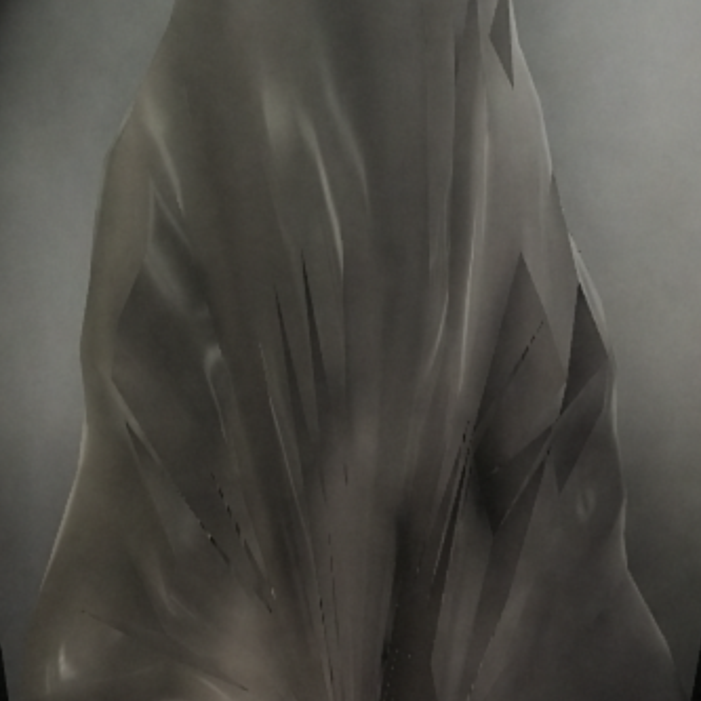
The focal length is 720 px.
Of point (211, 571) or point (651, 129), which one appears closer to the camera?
point (211, 571)

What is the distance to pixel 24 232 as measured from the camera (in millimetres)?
114

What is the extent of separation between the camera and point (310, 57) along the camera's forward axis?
0.061 m

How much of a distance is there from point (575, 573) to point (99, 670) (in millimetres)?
52

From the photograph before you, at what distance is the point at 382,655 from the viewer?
0.078 metres

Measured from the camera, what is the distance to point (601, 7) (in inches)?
4.10

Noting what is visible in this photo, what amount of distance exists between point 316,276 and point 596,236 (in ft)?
0.215

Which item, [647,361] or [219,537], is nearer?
[219,537]

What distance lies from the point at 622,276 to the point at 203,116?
75 millimetres

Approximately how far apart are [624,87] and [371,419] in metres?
0.071

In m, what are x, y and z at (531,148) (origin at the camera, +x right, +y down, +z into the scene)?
(0.020, -0.022, 0.077)

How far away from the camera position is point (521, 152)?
7.5 cm

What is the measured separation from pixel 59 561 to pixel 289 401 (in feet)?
0.106

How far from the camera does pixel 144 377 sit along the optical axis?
0.221ft

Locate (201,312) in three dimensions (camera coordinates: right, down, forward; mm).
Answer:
(-15, -4, 70)

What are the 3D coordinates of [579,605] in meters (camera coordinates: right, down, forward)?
(0.027, 0.030, 0.088)

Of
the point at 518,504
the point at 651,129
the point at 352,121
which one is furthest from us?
the point at 651,129

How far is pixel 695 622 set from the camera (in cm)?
12.6

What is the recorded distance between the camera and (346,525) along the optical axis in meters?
0.073

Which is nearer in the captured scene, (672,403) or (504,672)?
(504,672)

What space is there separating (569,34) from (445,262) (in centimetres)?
5.7

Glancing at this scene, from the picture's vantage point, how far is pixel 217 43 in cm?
6.3

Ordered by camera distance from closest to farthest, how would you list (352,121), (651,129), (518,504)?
(352,121)
(518,504)
(651,129)
